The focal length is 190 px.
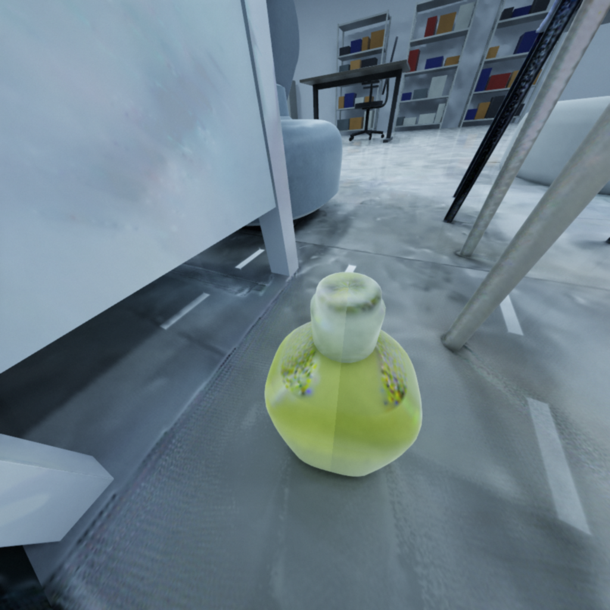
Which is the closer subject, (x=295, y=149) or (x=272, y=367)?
(x=272, y=367)

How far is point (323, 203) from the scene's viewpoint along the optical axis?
1.980 ft

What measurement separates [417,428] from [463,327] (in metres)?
0.22

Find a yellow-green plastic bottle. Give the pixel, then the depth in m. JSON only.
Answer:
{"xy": [350, 433], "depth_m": 0.096}

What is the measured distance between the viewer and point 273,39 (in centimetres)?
49.4

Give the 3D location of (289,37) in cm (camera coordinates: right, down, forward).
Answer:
(-4.3, -75.6, 54.4)

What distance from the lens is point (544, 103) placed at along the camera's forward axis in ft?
0.95

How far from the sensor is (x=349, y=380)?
8.8 cm

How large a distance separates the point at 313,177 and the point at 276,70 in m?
0.32

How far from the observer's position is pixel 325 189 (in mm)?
584

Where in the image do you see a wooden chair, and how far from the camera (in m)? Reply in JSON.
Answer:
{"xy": [581, 166], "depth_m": 0.137}

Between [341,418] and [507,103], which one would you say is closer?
[341,418]

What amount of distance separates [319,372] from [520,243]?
0.23m

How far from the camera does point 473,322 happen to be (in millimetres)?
243

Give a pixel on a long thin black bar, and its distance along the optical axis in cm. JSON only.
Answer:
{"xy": [509, 109], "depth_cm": 42.8}

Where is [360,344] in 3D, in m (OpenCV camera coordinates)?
(0.022, 0.016, 0.078)

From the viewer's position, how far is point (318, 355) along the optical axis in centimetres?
9.3

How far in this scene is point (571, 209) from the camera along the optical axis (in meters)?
0.15

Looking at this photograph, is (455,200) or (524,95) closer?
(524,95)

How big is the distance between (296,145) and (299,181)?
0.238 ft
